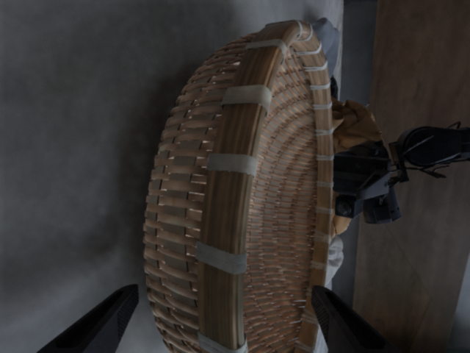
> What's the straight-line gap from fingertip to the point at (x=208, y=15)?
206 mm
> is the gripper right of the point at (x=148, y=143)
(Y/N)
Y
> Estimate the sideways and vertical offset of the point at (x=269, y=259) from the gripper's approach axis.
43 mm right, 68 mm down
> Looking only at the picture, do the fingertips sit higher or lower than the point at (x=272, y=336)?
higher
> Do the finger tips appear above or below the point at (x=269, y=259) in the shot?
below
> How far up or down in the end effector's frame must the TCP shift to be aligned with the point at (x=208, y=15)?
167 mm up
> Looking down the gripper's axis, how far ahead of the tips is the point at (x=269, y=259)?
186 mm
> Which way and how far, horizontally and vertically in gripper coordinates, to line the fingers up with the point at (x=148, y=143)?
47 mm left, 72 mm up
